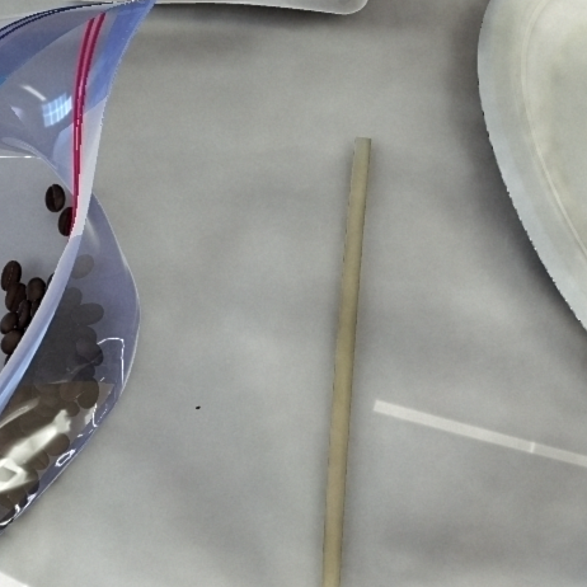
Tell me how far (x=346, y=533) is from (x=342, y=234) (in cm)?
8.9

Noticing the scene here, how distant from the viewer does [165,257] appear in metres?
0.154

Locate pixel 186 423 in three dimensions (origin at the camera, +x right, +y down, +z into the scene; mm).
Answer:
(-32, 37, 141)

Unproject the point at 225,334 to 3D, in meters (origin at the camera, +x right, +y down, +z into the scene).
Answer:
(-0.020, 0.012, 0.147)

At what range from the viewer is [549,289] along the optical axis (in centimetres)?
14.7

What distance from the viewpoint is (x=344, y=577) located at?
12.8 cm

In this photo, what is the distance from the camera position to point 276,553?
130 mm

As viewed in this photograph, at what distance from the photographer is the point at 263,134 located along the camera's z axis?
164mm

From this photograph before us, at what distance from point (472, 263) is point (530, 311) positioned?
2.4 centimetres

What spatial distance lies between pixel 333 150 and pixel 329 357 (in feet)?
0.223

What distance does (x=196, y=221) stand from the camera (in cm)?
15.7

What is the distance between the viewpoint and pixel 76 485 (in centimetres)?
13.7

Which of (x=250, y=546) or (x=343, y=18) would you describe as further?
(x=343, y=18)

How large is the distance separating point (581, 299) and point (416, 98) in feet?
0.294

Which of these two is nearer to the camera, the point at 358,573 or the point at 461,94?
the point at 358,573

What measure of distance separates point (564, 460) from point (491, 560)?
0.039m

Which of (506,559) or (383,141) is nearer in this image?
(506,559)

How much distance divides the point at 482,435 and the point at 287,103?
0.125 m

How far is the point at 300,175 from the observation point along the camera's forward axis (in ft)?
0.523

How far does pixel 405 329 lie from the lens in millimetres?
145

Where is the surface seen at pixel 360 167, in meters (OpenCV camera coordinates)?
(0.021, -0.041, 0.157)
